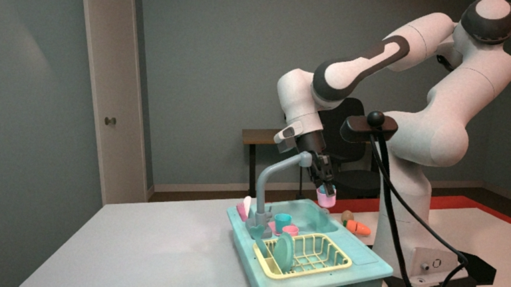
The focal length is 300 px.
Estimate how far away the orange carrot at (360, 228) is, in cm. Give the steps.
Actual size ≈ 8.4 cm
Endpoints: (343, 223), (370, 232)
Size in pixels = √((370 − 343)² + (232 − 223)²) = 28 px
Depth = focal length × actual size ÷ size in pixels = 300 × 8.4 ÷ 28 = 90.0 cm
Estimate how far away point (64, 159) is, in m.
1.70
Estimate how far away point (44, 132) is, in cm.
152.9
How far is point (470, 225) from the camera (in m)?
1.02
